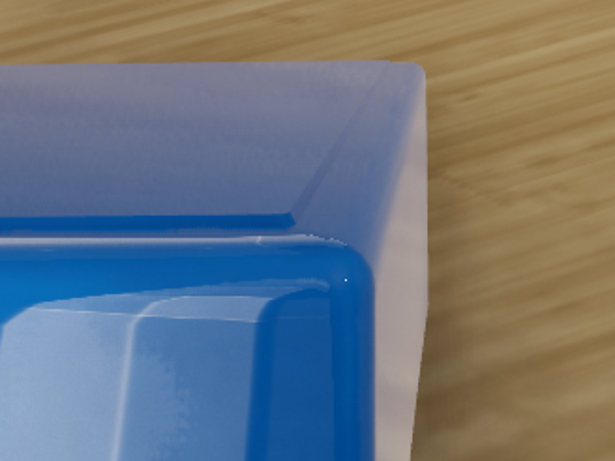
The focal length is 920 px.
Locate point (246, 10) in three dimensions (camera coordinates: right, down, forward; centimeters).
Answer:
(-1.4, -5.2, 22.3)

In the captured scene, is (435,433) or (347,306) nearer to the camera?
(347,306)

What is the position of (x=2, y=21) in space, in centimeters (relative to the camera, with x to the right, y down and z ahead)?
(-7.1, -4.9, 22.9)

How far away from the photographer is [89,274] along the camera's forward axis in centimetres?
5.6

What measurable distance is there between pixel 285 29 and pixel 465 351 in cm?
9.5

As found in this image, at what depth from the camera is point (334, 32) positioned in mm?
215

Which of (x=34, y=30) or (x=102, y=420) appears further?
(x=34, y=30)

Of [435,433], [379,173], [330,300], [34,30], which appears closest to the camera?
[330,300]

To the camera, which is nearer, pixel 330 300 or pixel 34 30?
pixel 330 300

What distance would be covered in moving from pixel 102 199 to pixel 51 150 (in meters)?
0.021

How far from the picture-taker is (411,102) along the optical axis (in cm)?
11.7

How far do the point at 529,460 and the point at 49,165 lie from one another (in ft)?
0.325

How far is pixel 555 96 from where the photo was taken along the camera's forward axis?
195mm

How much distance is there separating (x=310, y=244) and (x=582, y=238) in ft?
0.417

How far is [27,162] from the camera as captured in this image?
0.079m

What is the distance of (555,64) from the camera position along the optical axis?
20.1cm

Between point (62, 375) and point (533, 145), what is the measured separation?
0.479 ft

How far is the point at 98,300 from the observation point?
5.6 cm

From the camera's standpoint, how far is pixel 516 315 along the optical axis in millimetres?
163

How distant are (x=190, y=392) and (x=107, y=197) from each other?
0.017m

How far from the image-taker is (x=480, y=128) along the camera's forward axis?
19.2 centimetres

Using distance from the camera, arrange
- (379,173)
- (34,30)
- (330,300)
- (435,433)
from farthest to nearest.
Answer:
(34,30), (435,433), (379,173), (330,300)

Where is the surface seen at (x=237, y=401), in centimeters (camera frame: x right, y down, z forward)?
(-0.4, 1.0, 5.6)
